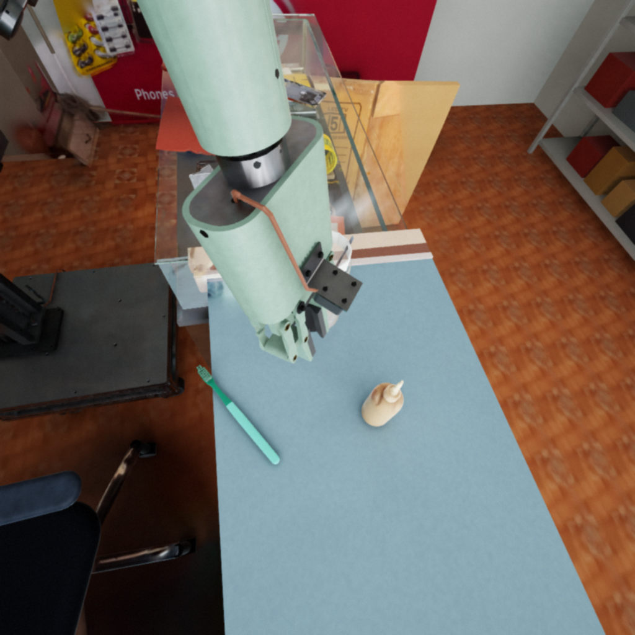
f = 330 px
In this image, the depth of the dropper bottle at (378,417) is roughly 16 in.
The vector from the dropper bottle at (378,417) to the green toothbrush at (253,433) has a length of 6 in.
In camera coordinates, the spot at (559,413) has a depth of 61 in.
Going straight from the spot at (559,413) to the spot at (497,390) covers 12 in.
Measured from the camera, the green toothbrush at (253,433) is 17 in away.
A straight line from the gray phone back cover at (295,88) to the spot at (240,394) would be 32 in long.
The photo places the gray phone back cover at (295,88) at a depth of 35 in.
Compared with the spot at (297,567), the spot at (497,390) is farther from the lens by 48 in.
